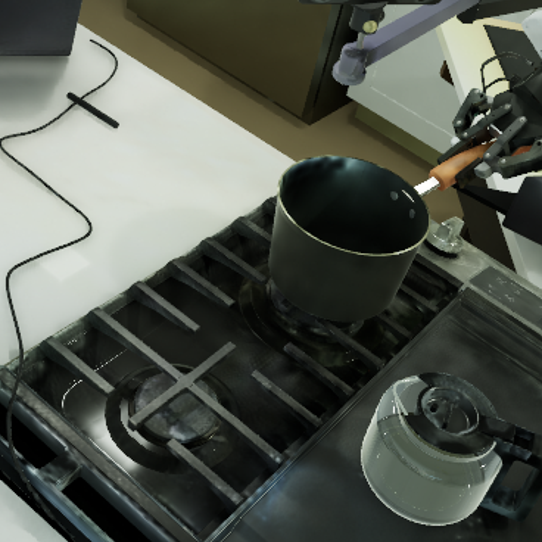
viewer distance to the saucepan (centimetres): 99.0
true width of the glass pot near x=442, y=433 (centimetres): 16.9
the glass pot near x=442, y=433 compared to the black stovetop grate near x=106, y=326, nearer: glass pot
